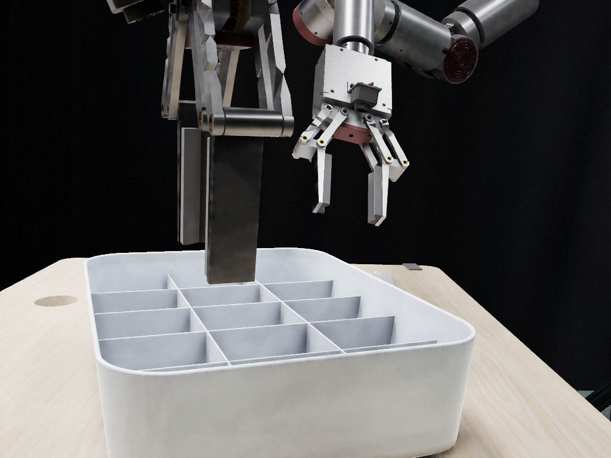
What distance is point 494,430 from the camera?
41.9 centimetres

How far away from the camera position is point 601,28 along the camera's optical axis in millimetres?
1716

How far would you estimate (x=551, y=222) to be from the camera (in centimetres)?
183.1

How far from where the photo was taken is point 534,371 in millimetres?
531

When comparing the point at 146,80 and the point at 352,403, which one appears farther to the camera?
the point at 146,80

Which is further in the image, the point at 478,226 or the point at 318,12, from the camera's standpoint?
the point at 478,226

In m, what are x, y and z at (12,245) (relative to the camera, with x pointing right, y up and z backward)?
(-0.802, -0.045, -1.640)

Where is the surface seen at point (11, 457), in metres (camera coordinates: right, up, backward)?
(-0.180, -0.140, -0.368)

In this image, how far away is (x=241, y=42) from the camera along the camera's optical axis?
0.255m

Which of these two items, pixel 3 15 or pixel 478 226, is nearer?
pixel 3 15

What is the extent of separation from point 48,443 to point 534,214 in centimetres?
168.3

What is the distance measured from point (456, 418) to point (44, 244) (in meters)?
1.496

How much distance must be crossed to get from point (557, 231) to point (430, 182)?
0.459 m

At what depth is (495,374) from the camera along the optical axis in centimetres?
52.2

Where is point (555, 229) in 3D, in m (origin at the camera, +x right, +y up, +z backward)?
(0.771, -0.003, -1.848)

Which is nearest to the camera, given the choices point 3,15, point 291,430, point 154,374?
point 154,374

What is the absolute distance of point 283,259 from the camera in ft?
2.112

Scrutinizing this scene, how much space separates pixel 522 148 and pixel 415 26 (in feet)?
3.468

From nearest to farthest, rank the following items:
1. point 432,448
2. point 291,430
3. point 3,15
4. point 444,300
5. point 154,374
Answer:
point 154,374, point 291,430, point 432,448, point 444,300, point 3,15

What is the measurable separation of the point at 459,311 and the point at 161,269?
35.1 cm

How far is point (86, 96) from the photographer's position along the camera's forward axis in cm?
155.2

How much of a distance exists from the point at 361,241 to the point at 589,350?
86.3cm

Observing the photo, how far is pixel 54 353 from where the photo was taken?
54.2cm
